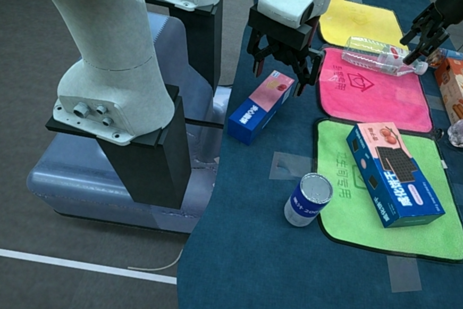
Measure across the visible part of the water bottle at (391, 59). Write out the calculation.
Physical size ≈ 21.5 cm
Endpoints: (344, 46), (420, 68)
Size in the image = sqrt((420 - 344)^2 + (68 - 46)^2) = 79 px
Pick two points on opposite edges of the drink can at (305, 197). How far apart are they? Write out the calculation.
Physical size ≈ 5.1 cm
Endpoints: (295, 188), (320, 211)
Size in the image = sqrt((320 - 295)^2 + (211 - 188)^2) = 34 px
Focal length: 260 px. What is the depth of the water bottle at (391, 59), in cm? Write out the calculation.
Depth = focal length * physical size / size in the image = 260 * 21.5 / 79 = 70.8 cm
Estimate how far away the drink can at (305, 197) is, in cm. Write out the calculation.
Depth = focal length * physical size / size in the image = 260 * 5.1 / 34 = 39.0 cm
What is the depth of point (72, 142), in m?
0.882
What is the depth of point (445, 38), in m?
0.580
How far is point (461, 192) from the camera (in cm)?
55.2
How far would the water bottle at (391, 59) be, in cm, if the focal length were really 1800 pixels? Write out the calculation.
Depth = focal length * physical size / size in the image = 1800 * 21.5 / 79 = 489.9 cm
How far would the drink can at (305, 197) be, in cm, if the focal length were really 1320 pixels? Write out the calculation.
Depth = focal length * physical size / size in the image = 1320 * 5.1 / 34 = 198.0 cm
